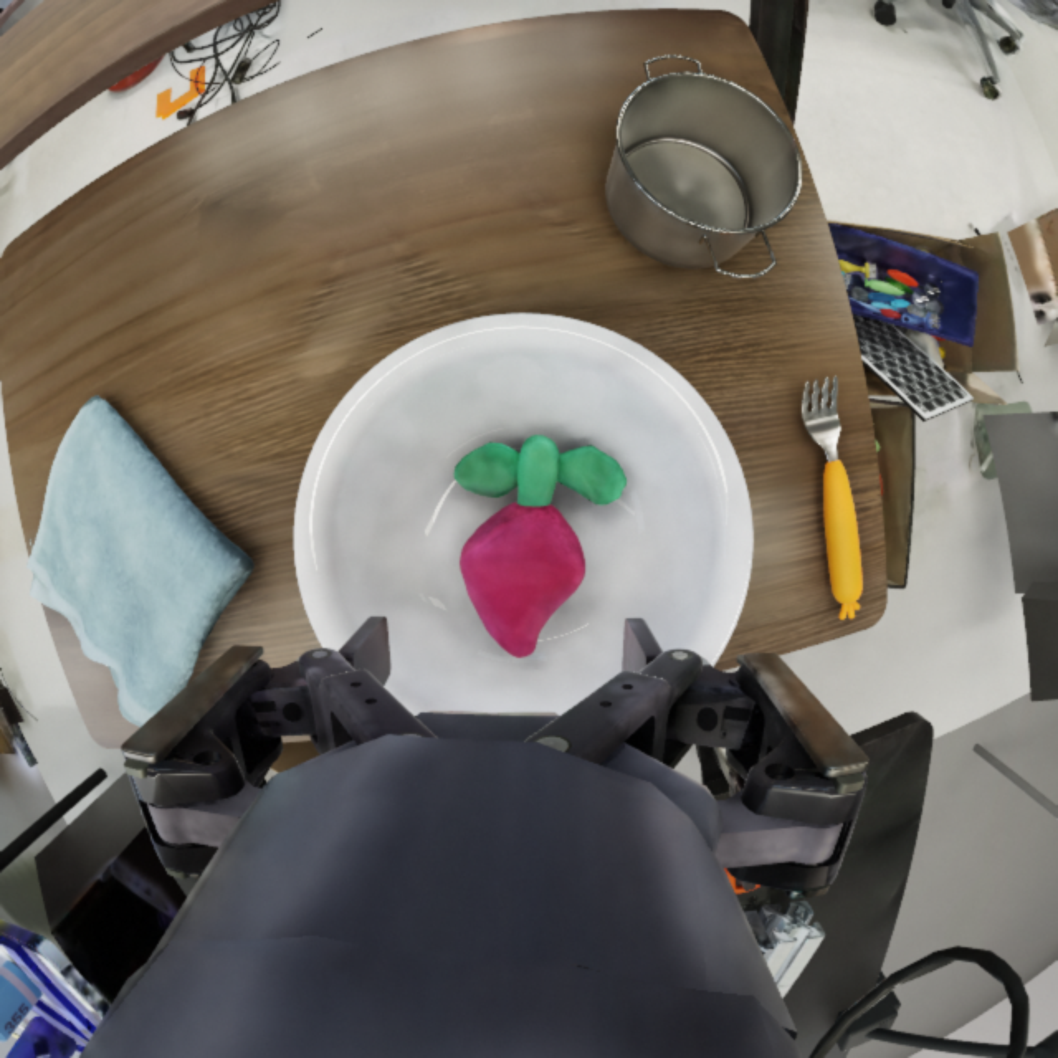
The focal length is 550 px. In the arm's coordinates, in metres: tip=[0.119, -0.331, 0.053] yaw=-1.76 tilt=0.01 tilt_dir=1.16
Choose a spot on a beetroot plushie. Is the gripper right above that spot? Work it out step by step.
Beetroot plushie: at (509, 572)
Going straight down, the gripper lands at: (516, 587)
Error right in the picture ~ -0.002 m
Error up in the picture ~ 0.007 m
Picture right, in the arm's axes = (cos(yaw), sin(yaw)) = (cos(-1.76), sin(-1.76)) = (-0.188, -0.982)
Picture up, in the arm's axes = (-sin(yaw), cos(yaw)) = (0.982, -0.188)
Move = error right * picture right + error up * picture up = -0.002 * (-0.188, -0.982) + 0.007 * (0.982, -0.188) = (0.007, 0.001) m
Goal = tip + move = (0.119, -0.331) + (0.007, 0.001) = (0.126, -0.330) m
Length of the move = sqrt(0.007**2 + 0.001**2) = 0.007 m
Lined up (within 0.02 m)? 0.007 < 0.02, so yes
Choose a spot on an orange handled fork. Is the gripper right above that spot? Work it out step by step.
Orange handled fork: at (848, 562)
Going straight down, the gripper lands at: (516, 587)
Error right in the picture ~ 0.196 m
Error up in the picture ~ 0.004 m
Picture right, in the arm's axes = (cos(yaw), sin(yaw)) = (cos(-1.76), sin(-1.76)) = (-0.188, -0.982)
Picture up, in the arm's axes = (-sin(yaw), cos(yaw)) = (0.982, -0.188)
Move = error right * picture right + error up * picture up = 0.196 * (-0.188, -0.982) + 0.004 * (0.982, -0.188) = (-0.033, -0.193) m
Goal = tip + move = (0.119, -0.331) + (-0.033, -0.193) = (0.086, -0.524) m
Length of the move = sqrt((-0.033)**2 + (-0.193)**2) = 0.196 m
Lined up (within 0.02 m)? 0.196 >= 0.02, so no
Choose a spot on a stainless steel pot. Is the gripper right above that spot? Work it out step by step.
Stainless steel pot: at (719, 169)
Going straight down, the gripper lands at: (516, 587)
Error right in the picture ~ 0.121 m
Error up in the picture ~ 0.241 m
Picture right, in the arm's axes = (cos(yaw), sin(yaw)) = (cos(-1.76), sin(-1.76)) = (-0.188, -0.982)
Picture up, in the arm's axes = (-sin(yaw), cos(yaw)) = (0.982, -0.188)
Move = error right * picture right + error up * picture up = 0.121 * (-0.188, -0.982) + 0.241 * (0.982, -0.188) = (0.214, -0.164) m
Goal = tip + move = (0.119, -0.331) + (0.214, -0.164) = (0.333, -0.495) m
Length of the move = sqrt(0.214**2 + (-0.164)**2) = 0.270 m
Lined up (within 0.02 m)? 0.270 >= 0.02, so no
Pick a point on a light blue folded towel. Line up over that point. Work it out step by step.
Light blue folded towel: at (151, 549)
Going straight down, the gripper lands at: (516, 587)
Error right in the picture ~ -0.225 m
Error up in the picture ~ 0.012 m
Picture right, in the arm's axes = (cos(yaw), sin(yaw)) = (cos(-1.76), sin(-1.76)) = (-0.188, -0.982)
Picture up, in the arm's axes = (-sin(yaw), cos(yaw)) = (0.982, -0.188)
Move = error right * picture right + error up * picture up = -0.225 * (-0.188, -0.982) + 0.012 * (0.982, -0.188) = (0.054, 0.219) m
Goal = tip + move = (0.119, -0.331) + (0.054, 0.219) = (0.173, -0.112) m
Length of the move = sqrt(0.054**2 + 0.219**2) = 0.226 m
Lined up already (within 0.02 m)? 0.226 >= 0.02, so no
